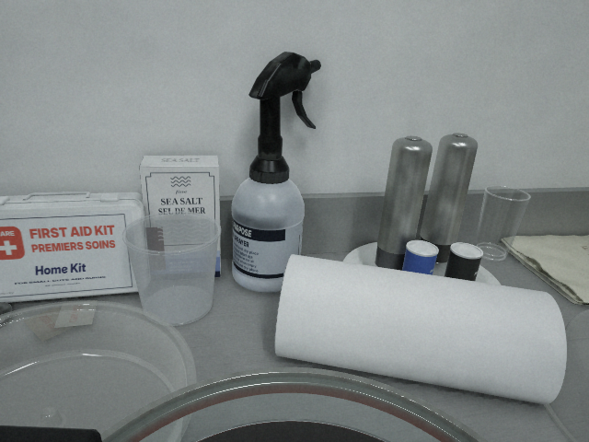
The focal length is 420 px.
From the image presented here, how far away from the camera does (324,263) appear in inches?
18.13

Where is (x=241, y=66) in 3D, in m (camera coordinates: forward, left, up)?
(0.566, 0.072, 0.210)

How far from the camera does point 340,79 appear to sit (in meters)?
0.60

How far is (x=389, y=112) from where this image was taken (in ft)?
2.10

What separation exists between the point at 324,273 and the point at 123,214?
0.27 m

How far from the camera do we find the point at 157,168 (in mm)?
528

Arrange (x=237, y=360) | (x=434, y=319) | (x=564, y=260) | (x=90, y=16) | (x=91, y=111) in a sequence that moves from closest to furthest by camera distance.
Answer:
(x=434, y=319) < (x=237, y=360) < (x=90, y=16) < (x=91, y=111) < (x=564, y=260)

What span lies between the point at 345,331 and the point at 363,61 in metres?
0.39

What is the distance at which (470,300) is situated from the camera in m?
0.42

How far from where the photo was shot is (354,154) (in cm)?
65.5

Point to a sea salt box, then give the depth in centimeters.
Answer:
(202, 189), 55.1 centimeters

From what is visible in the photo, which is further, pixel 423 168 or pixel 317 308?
pixel 423 168

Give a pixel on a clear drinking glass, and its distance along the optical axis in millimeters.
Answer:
(492, 221), 679 millimeters

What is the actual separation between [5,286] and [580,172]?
0.93 meters

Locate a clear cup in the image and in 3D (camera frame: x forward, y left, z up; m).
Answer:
[153,240], at (0.547, 0.185, -0.026)

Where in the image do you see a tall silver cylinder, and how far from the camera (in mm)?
(399, 205), 547 mm

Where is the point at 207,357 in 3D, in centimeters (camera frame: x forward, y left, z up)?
(46.4, 9.7, -15.2)

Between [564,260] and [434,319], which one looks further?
[564,260]

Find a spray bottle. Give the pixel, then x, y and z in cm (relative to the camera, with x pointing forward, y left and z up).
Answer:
[267,221], at (53.5, 3.5, -0.1)

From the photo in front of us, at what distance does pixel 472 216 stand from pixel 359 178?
225 mm

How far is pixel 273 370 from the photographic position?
0.25 m

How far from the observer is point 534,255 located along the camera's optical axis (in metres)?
0.70

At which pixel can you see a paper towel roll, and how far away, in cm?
[388, 311], 41.9 cm
